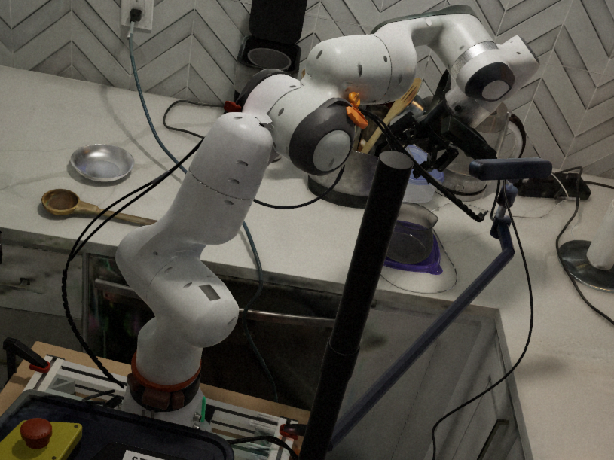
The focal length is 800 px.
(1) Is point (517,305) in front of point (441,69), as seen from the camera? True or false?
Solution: True
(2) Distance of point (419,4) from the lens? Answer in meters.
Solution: 1.94 m
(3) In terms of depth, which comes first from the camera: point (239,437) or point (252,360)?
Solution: Point (239,437)
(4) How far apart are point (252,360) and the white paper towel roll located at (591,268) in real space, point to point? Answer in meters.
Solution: 0.81 m
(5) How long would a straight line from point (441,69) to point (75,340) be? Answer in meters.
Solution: 1.12 m
